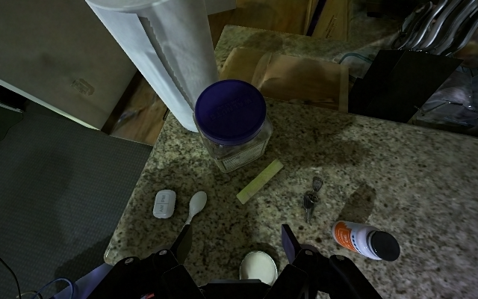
The range from the camera to the knife block is 0.389 m.
Side to side, the width of the small white box at pixel (161,201) is about 0.045 m.
Seen from the camera, of the knife at pixel (423,27) and the yellow sponge the further one is the knife.
